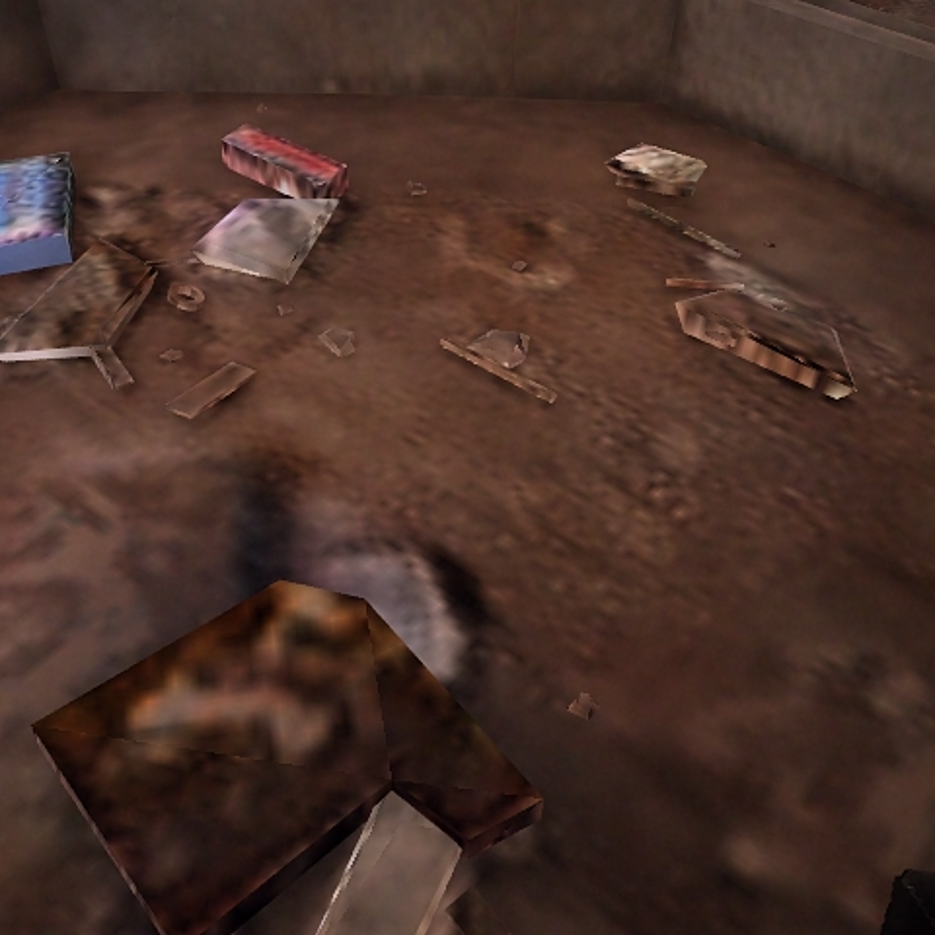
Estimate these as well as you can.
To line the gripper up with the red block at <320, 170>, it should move 2.2 centimetres left and 2.7 centimetres up.
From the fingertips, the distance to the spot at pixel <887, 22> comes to 27.2 centimetres.
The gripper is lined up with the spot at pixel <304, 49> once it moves 3.0 centimetres left and 4.6 centimetres up.
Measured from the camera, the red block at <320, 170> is 23.6 centimetres away.
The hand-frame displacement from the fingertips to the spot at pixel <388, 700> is 0.4 centimetres left, 1.2 centimetres down and 4.4 centimetres forward.
